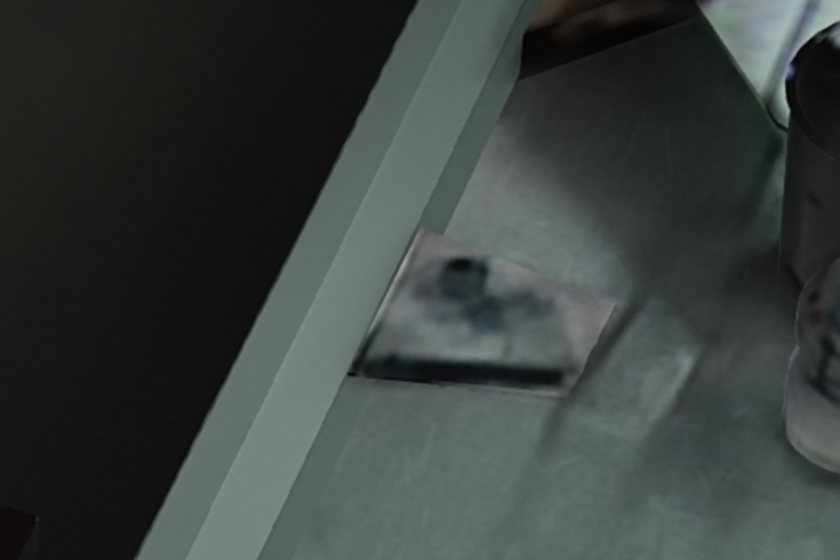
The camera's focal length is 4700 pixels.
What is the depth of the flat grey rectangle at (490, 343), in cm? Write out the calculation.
Actual size ≈ 9.0 cm
Edges: (383, 301), (578, 377)
Size in the image = √((578 − 383)² + (377 − 301)²) = 209 px
Depth = focal length × actual size ÷ size in the image = 4700 × 9.0 ÷ 209 = 202.4 cm
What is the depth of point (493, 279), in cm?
194.9
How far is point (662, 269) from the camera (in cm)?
195.9
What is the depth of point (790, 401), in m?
1.863
